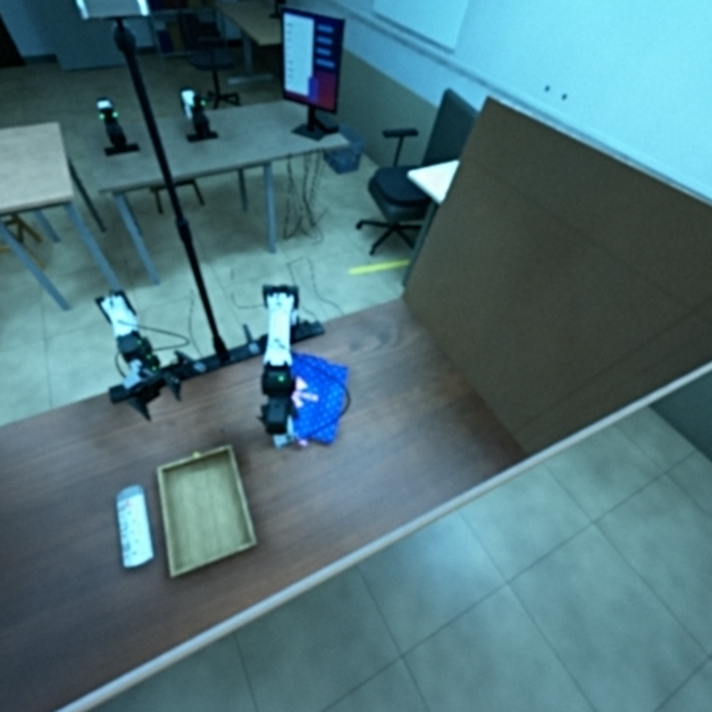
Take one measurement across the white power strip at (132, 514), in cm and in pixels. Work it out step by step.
Real size ≈ 20.5 cm
Endpoints: (129, 488), (139, 564)
Size in the image = √((139 - 129)² + (564 - 488)²) = 77 px
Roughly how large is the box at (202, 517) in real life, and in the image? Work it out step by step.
Real size ≈ 29.8 cm
Endpoints: (188, 458), (214, 562)
Size in the image = √((214 - 188)² + (562 - 458)²) = 107 px
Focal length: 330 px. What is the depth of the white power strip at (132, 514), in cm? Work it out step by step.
Distance = focal length · real size / size in the image = 330 · 20.5 / 77 = 87.9 cm
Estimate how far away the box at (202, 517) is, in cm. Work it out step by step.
Distance = focal length · real size / size in the image = 330 · 29.8 / 107 = 91.9 cm
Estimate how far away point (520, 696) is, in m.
1.317
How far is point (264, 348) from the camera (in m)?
1.241
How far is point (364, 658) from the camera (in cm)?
135.9
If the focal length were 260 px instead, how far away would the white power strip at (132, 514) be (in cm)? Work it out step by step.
Distance = focal length · real size / size in the image = 260 · 20.5 / 77 = 69.2 cm
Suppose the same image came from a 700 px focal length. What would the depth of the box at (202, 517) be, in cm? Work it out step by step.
Distance = focal length · real size / size in the image = 700 · 29.8 / 107 = 195.0 cm
